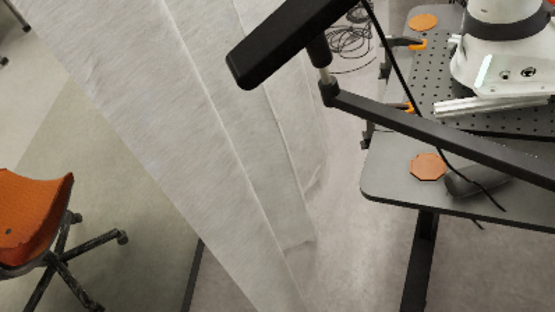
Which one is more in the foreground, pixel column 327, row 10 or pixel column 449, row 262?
pixel column 327, row 10
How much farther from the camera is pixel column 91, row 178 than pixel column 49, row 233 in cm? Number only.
77
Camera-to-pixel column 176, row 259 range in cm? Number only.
181
